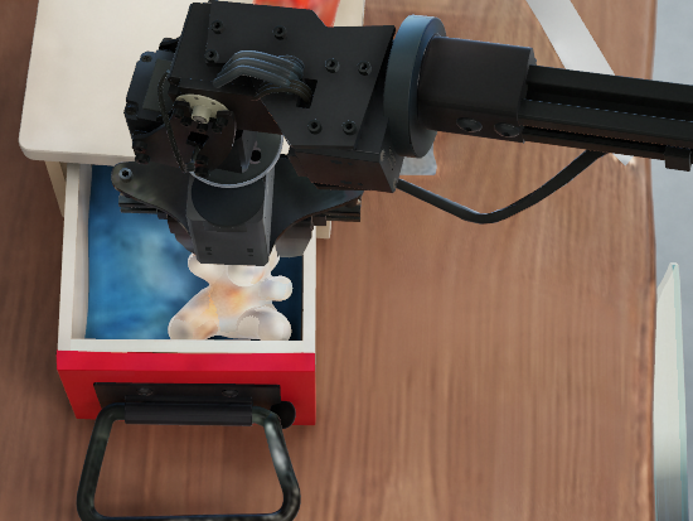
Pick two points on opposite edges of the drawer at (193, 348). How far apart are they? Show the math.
Actual size ≈ 11.4 cm
Edges: (57, 348), (314, 348)
Apparent size = 314 - 57 = 257 px
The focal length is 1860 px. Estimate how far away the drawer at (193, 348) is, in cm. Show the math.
Depth = focal length × actual size / apparent size = 1860 × 11.4 / 257 = 82.5 cm
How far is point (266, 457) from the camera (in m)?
0.900
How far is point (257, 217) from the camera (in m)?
0.712
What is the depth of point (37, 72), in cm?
85.5
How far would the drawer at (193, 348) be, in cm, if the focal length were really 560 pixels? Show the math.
Depth = focal length × actual size / apparent size = 560 × 11.4 / 257 = 24.8 cm
